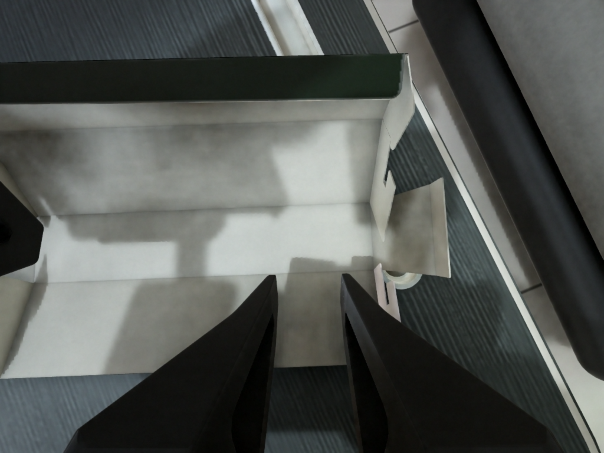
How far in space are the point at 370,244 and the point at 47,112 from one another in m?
0.14

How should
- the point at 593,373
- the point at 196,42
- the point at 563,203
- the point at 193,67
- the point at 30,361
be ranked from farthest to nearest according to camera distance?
the point at 593,373 → the point at 563,203 → the point at 196,42 → the point at 30,361 → the point at 193,67

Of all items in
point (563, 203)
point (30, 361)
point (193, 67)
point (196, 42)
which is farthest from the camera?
point (563, 203)

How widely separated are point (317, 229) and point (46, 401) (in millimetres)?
150

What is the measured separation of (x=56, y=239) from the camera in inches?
5.56

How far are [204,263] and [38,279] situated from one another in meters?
0.08

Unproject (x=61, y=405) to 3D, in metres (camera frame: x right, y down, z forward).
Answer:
(-0.112, 0.083, 0.137)

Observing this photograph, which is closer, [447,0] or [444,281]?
[444,281]

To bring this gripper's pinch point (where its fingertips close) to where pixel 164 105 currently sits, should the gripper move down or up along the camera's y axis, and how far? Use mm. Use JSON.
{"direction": "up", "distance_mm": 67}

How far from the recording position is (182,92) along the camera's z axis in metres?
0.09

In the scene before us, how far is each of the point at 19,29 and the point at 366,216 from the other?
202mm

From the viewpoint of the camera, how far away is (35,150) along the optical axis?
123 mm

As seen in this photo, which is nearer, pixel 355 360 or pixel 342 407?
pixel 355 360

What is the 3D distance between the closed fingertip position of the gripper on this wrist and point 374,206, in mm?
46

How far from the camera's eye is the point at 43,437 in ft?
0.45

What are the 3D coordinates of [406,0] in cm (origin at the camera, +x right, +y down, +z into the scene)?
(14.9, -32.1, 42.0)

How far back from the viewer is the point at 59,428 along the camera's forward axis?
136 millimetres

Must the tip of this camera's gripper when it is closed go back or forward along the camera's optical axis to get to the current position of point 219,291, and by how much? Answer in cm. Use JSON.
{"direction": "forward", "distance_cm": 1.9}

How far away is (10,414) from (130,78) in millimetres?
165

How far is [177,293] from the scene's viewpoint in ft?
0.45

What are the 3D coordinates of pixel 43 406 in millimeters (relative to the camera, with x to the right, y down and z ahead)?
(-120, 84, 137)

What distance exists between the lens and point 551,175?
0.28 metres

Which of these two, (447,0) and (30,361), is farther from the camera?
(447,0)

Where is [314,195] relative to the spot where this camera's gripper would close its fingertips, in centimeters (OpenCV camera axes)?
(0.3, -3.8, 2.1)

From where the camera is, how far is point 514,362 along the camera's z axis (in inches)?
5.38

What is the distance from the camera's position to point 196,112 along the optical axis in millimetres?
109

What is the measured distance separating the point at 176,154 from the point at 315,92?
70 mm
